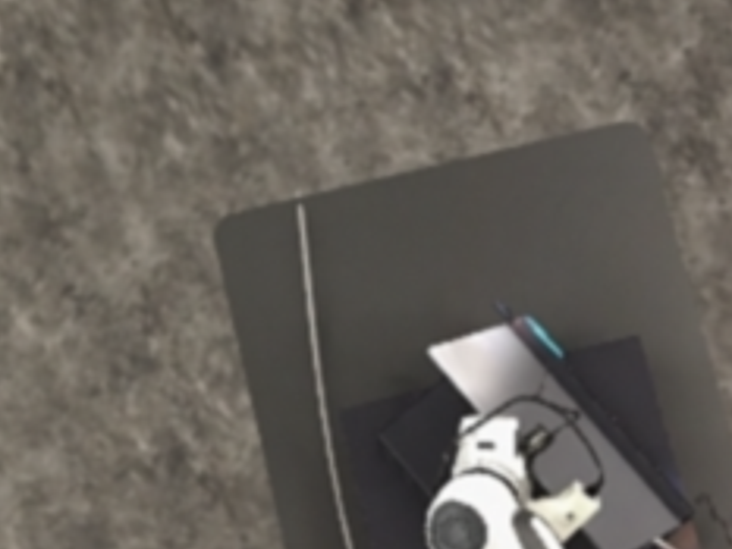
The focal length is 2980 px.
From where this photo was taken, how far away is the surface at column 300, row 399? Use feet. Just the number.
12.9
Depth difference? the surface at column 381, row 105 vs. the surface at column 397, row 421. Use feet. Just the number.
4.3
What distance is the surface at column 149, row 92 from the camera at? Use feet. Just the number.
16.8
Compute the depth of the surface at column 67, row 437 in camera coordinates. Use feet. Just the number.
16.3
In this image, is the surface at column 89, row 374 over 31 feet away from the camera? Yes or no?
no
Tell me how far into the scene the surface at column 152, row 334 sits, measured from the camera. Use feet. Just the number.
16.4
